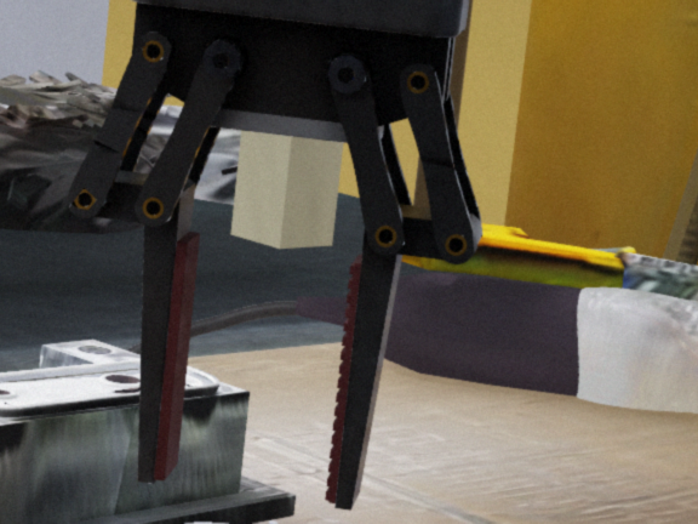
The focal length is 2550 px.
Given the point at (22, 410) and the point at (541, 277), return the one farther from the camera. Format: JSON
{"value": "point at (541, 277)"}
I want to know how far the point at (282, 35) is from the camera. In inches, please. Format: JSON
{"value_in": 27.7}
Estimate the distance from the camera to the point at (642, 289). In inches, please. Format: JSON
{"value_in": 52.7}
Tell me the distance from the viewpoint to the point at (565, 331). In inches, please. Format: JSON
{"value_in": 41.3}
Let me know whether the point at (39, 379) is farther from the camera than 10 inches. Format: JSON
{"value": true}
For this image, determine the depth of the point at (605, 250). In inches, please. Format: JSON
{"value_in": 56.0}
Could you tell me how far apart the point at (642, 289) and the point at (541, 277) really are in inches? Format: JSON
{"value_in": 2.2}
